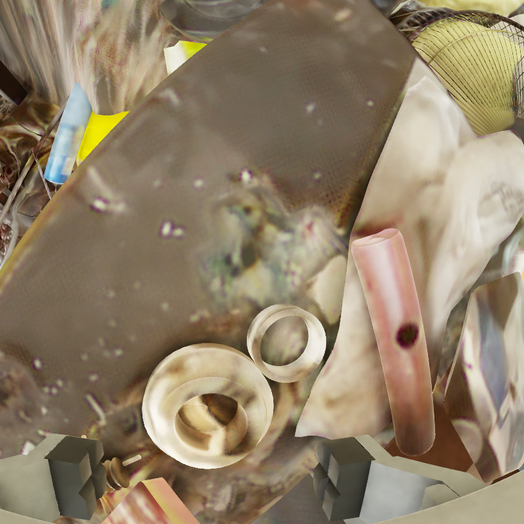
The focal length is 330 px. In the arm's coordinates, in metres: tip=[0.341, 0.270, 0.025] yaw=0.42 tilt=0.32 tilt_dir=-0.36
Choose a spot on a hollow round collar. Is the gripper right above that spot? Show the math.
Hollow round collar: at (195, 416)
Where the gripper would land: (186, 394)
Gap right in the image ≈ 0.003 m
Gap up in the image ≈ -0.010 m
Image right, in the arm's axes = (cos(yaw), sin(yaw)) = (cos(0.42), sin(0.42)) = (0.913, 0.408)
Image up, in the arm's axes = (-sin(yaw), cos(yaw)) = (-0.408, 0.913)
Move = gap right · image right + gap up · image up = 0.003 · (0.913, 0.408) + (-0.010) · (-0.408, 0.913) = (0.007, -0.008) m
Goal = tip + move = (0.341, 0.270) + (0.007, -0.008) = (0.348, 0.262) m
Distance to move = √(0.007² + (-0.008)²) = 0.011 m
Lined up (within 0.02 m)? 0.011 < 0.02, so yes
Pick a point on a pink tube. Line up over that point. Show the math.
Pink tube: at (405, 321)
Where the gripper would land: (186, 394)
Gap right in the image ≈ 0.065 m
Gap up in the image ≈ 0.036 m
Image right, in the arm's axes = (cos(yaw), sin(yaw)) = (cos(0.42), sin(0.42)) = (0.913, 0.408)
Image up, in the arm's axes = (-sin(yaw), cos(yaw)) = (-0.408, 0.913)
Move = gap right · image right + gap up · image up = 0.065 · (0.913, 0.408) + 0.036 · (-0.408, 0.913) = (0.045, 0.059) m
Goal = tip + move = (0.341, 0.270) + (0.045, 0.059) = (0.386, 0.329) m
Distance to move = √(0.045² + 0.059²) = 0.074 m
Lined up to begin with (within 0.02 m)? 0.074 ≥ 0.02, so no
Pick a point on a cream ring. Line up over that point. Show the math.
Cream ring: at (315, 342)
Where the gripper would land: (186, 394)
Gap right in the image ≈ 0.050 m
Gap up in the image ≈ 0.018 m
Image right, in the arm's axes = (cos(yaw), sin(yaw)) = (cos(0.42), sin(0.42)) = (0.913, 0.408)
Image up, in the arm's axes = (-sin(yaw), cos(yaw)) = (-0.408, 0.913)
Move = gap right · image right + gap up · image up = 0.050 · (0.913, 0.408) + 0.018 · (-0.408, 0.913) = (0.038, 0.037) m
Goal = tip + move = (0.341, 0.270) + (0.038, 0.037) = (0.379, 0.307) m
Distance to move = √(0.038² + 0.037²) = 0.053 m
Lined up to begin with (within 0.02 m)? 0.053 ≥ 0.02, so no
